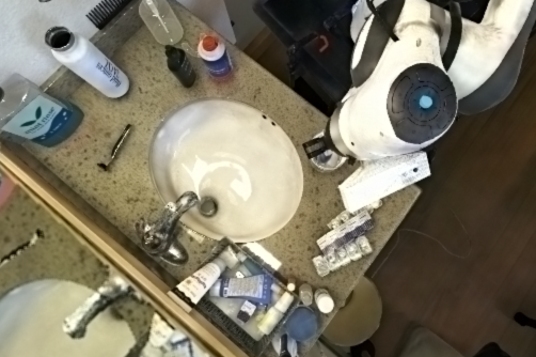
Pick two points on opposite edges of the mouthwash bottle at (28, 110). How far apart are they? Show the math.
True size ≈ 11.9 cm
Endpoints: (16, 134), (41, 88)
Size in pixels = √((41 − 16)² + (134 − 88)²) = 52 px
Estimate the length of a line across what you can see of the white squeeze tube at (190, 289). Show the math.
True size ≈ 11.5 cm
Endpoints: (177, 303), (215, 265)
Size in pixels = √((215 − 177)² + (303 − 265)²) = 54 px
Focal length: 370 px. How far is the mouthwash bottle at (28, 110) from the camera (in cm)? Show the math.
Distance from the camera = focal length × true size ÷ size in pixels = 370 × 11.9 ÷ 52 = 84.7 cm
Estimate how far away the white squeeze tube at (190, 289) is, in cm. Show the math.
Distance from the camera = focal length × true size ÷ size in pixels = 370 × 11.5 ÷ 54 = 78.8 cm
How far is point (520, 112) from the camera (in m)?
1.97
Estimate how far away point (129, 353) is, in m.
0.52
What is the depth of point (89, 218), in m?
0.82
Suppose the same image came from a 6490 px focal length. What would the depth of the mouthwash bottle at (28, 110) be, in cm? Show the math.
Distance from the camera = focal length × true size ÷ size in pixels = 6490 × 11.9 ÷ 52 = 1485.2 cm
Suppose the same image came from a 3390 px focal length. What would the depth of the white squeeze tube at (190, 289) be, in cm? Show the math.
Distance from the camera = focal length × true size ÷ size in pixels = 3390 × 11.5 ÷ 54 = 721.9 cm
